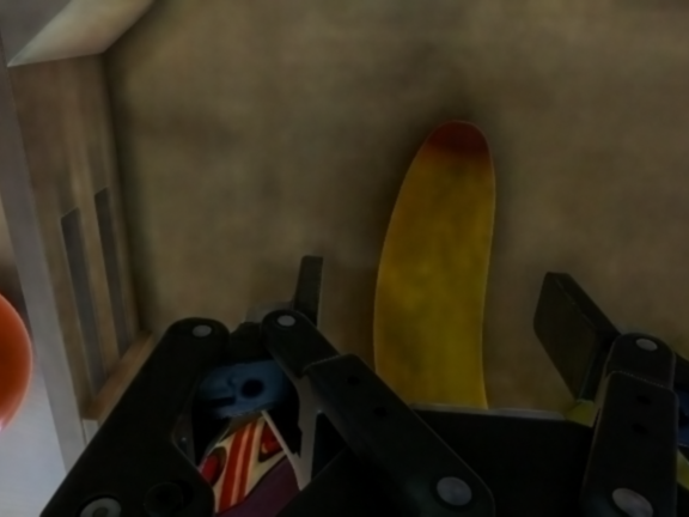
How would the gripper need to translate, in its own coordinates, for its tips to touch the point at (247, 115)? Use inches. Round it. Leave out the unit. Use signs: + is left and up and forward.
(2, 2, 0)
In this image, is the point at (491, 78) less than 1 inch from the tips of the fingers? (yes/no)
No
